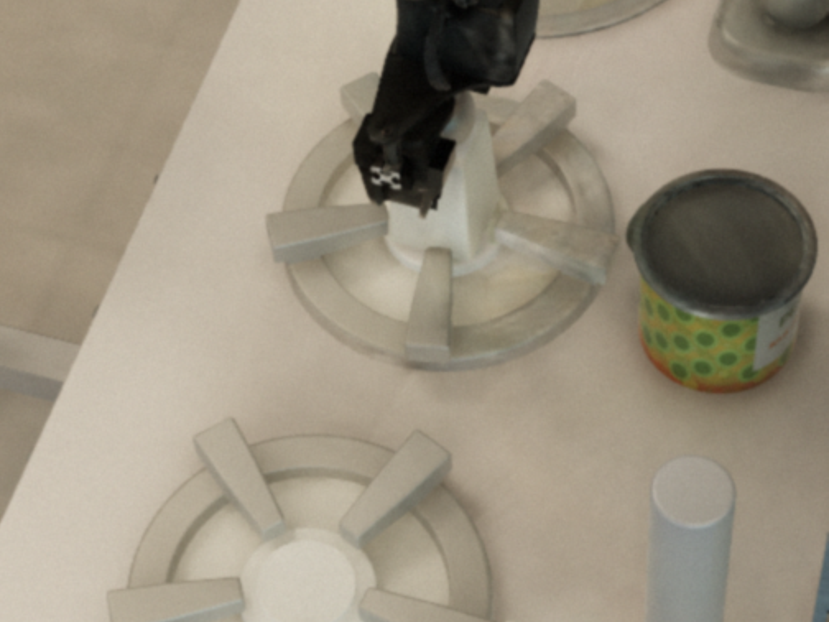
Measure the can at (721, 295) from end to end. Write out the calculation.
True span ≈ 8.3 cm
Edge pixels: (721, 169), (721, 392)
Apparent span = 392 − 169 = 223 px
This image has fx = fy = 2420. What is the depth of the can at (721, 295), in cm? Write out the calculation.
Depth = focal length × true span / apparent span = 2420 × 8.3 / 223 = 90.1 cm
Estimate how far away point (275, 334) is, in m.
0.94
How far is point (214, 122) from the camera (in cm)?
101.0
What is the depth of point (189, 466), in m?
0.91
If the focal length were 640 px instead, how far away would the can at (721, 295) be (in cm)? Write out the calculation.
Depth = focal length × true span / apparent span = 640 × 8.3 / 223 = 23.8 cm
